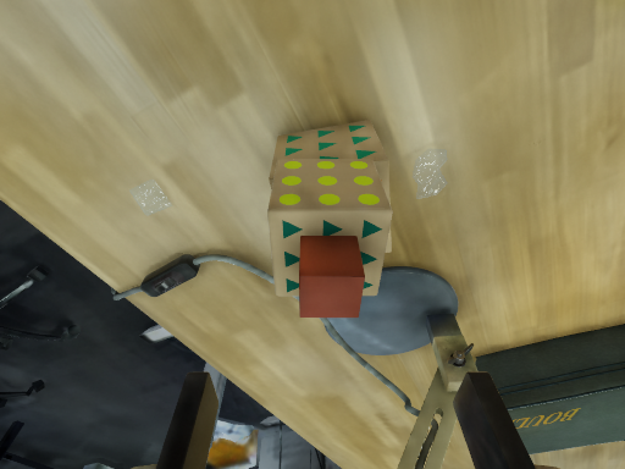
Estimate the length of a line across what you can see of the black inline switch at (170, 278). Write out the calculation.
Physical size ~ 2.4 cm
Opposite edges: (163, 265), (175, 286)
Size in pixels = sqrt((175 - 163)**2 + (286 - 265)**2) = 24 px
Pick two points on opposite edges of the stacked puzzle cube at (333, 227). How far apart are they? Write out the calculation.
Physical size ~ 5.3 cm
Opposite edges: (268, 227), (389, 227)
Size in pixels = 389 - 268 = 121 px
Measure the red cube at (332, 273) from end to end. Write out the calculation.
Physical size ~ 3.5 cm
Opposite edges: (332, 236), (332, 317)
Size in pixels = 317 - 236 = 81 px
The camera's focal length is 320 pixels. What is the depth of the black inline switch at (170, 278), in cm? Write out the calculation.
Distance from the camera = focal length * physical size / size in pixels = 320 * 2.4 / 24 = 32.0 cm
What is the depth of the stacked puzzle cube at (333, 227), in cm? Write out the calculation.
Distance from the camera = focal length * physical size / size in pixels = 320 * 5.3 / 121 = 14.0 cm
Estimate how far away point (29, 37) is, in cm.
20.1
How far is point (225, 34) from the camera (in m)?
0.20
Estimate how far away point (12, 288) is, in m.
1.40
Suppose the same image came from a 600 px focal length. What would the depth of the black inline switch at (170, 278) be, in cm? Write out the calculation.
Distance from the camera = focal length * physical size / size in pixels = 600 * 2.4 / 24 = 60.0 cm
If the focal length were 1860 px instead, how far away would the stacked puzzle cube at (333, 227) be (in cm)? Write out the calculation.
Distance from the camera = focal length * physical size / size in pixels = 1860 * 5.3 / 121 = 81.5 cm
